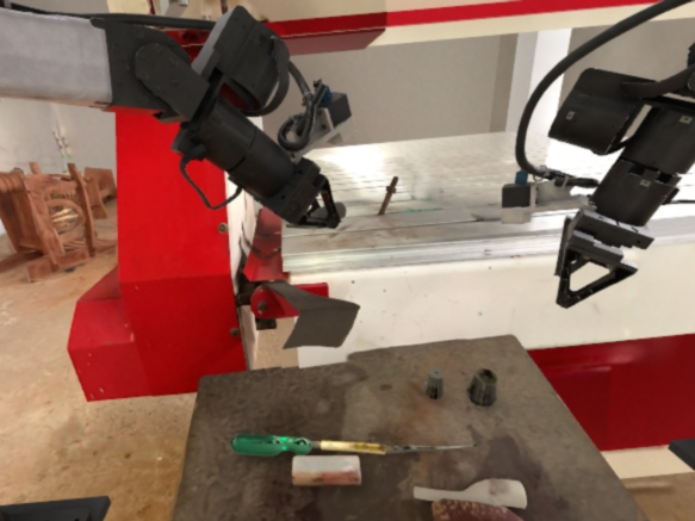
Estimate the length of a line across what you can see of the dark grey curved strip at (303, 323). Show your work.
Actual span ≈ 9.1 cm
Opposite edges: (295, 348), (313, 293)
Apparent span = √((313 − 295)² + (348 − 293)²) = 58 px
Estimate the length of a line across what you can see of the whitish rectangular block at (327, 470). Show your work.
Actual span ≈ 9.4 cm
Opposite edges: (292, 470), (360, 470)
Apparent span = 360 − 292 = 68 px
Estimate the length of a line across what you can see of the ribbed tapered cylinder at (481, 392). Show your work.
Actual span ≈ 6.0 cm
Opposite edges: (481, 368), (481, 406)
Apparent span = 406 − 368 = 38 px
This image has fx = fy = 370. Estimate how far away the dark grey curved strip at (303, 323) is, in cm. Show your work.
Depth = focal length × actual span / apparent span = 370 × 9.1 / 58 = 58.1 cm
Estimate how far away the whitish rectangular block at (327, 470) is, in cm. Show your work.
Depth = focal length × actual span / apparent span = 370 × 9.4 / 68 = 51.1 cm
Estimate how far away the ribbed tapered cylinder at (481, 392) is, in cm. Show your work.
Depth = focal length × actual span / apparent span = 370 × 6.0 / 38 = 58.4 cm
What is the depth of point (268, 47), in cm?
34.3
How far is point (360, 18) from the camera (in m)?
0.709
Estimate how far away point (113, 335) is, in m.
0.714
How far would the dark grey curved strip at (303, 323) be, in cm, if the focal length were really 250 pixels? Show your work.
Depth = focal length × actual span / apparent span = 250 × 9.1 / 58 = 39.2 cm
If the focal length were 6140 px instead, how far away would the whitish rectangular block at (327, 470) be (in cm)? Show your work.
Depth = focal length × actual span / apparent span = 6140 × 9.4 / 68 = 848.8 cm
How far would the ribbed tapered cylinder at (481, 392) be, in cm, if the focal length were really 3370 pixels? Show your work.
Depth = focal length × actual span / apparent span = 3370 × 6.0 / 38 = 532.1 cm
